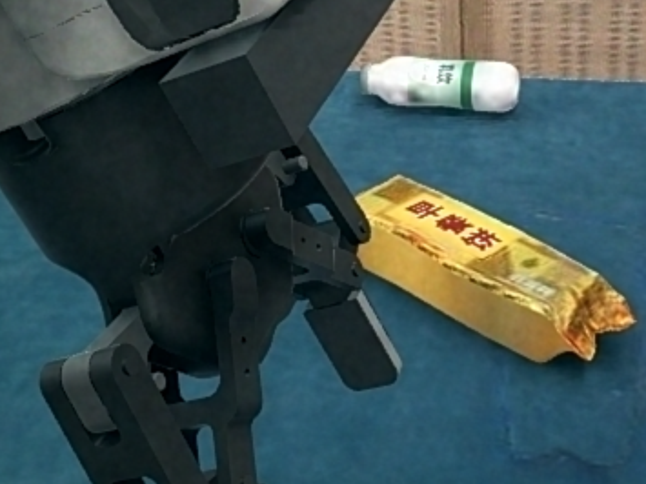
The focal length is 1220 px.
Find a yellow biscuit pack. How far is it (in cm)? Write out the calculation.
Position in the image: (472, 273)
Edge pixels: (462, 322), (512, 227)
Size in the image = √((512 − 462)² + (322 − 227)²) = 107 px
Real size ≈ 6.7 cm
Depth = focal length × real size / size in the image = 1220 × 6.7 / 107 = 76.4 cm
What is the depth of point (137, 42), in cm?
29.8
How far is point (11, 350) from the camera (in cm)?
72.4
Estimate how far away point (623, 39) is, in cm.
151.0
